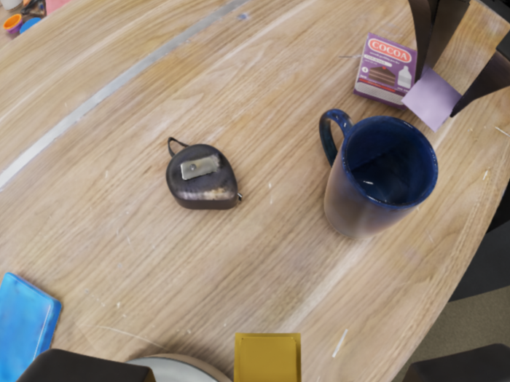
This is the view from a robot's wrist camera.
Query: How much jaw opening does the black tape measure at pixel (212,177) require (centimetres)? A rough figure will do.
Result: Approximately 7 centimeters.
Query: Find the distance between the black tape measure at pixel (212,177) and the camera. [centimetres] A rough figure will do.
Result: Approximately 32 centimeters.
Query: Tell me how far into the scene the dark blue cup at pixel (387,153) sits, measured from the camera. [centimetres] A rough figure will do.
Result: Approximately 31 centimeters.
